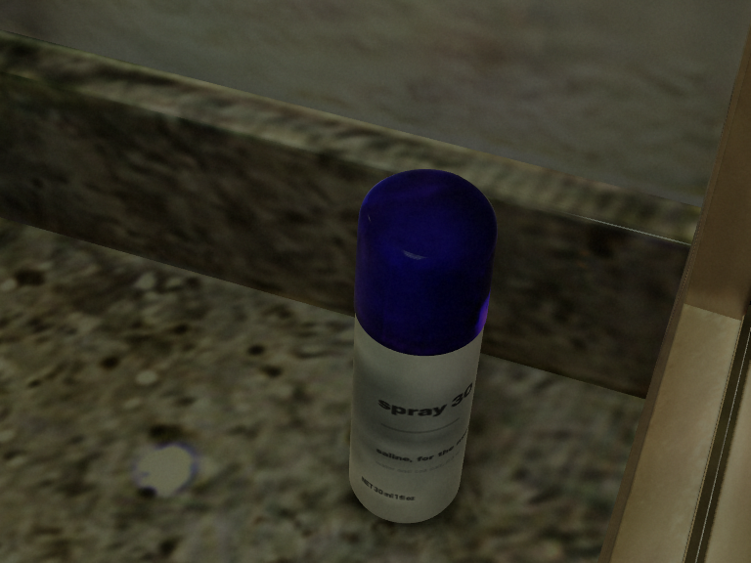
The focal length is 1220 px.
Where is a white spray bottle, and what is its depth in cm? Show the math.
Pixel: (392, 477)
Endpoints: (351, 415), (468, 427)
Apparent span = sqrt((468 - 351)^2 + (427 - 415)^2) = 118 px
True span: about 3.5 cm
Depth = focal length * true span / apparent span = 1220 * 3.5 / 118 = 36.2 cm
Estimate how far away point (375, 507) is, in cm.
37.8
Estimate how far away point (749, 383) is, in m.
0.200
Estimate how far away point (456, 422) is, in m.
0.350
